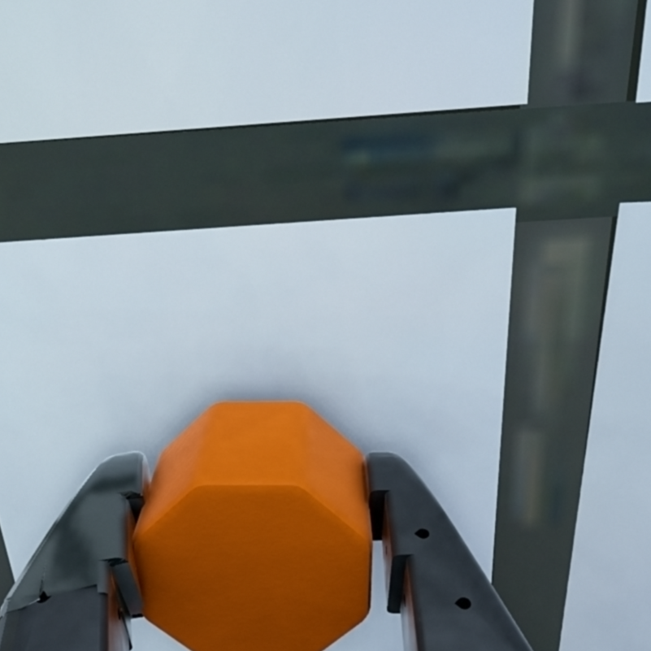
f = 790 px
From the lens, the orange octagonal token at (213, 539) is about 4 in away.
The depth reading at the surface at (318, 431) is 4 in.
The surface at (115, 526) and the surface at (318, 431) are 1 in apart.
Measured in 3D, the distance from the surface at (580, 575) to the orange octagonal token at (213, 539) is 3 in.
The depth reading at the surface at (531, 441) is 5 in.
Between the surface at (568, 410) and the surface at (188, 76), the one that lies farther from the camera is the surface at (568, 410).
